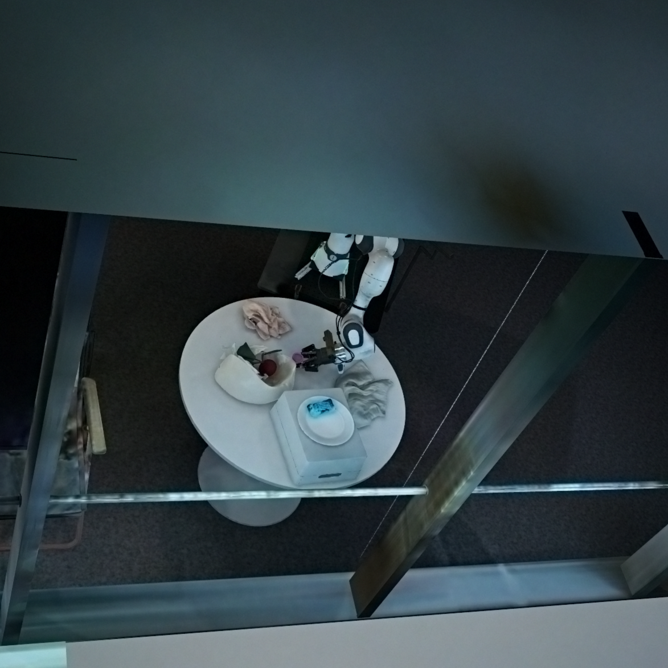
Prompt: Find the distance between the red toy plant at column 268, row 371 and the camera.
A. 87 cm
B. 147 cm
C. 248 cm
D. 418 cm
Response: D. 418 cm

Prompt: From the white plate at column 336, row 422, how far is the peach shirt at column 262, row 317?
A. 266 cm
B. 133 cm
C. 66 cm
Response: C. 66 cm

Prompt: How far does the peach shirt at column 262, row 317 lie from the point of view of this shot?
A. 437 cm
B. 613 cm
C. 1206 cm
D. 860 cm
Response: A. 437 cm

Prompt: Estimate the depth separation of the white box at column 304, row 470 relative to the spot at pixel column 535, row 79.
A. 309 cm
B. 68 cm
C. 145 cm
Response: B. 68 cm

